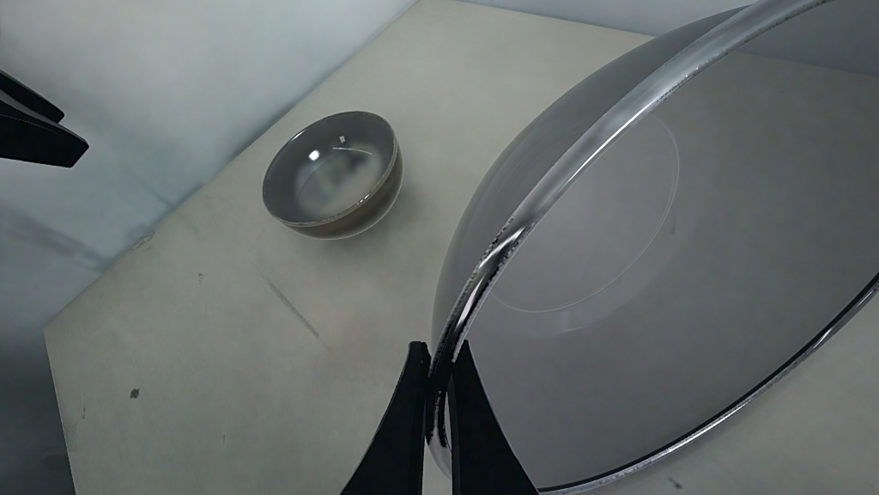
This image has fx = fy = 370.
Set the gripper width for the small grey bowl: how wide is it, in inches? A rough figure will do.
5

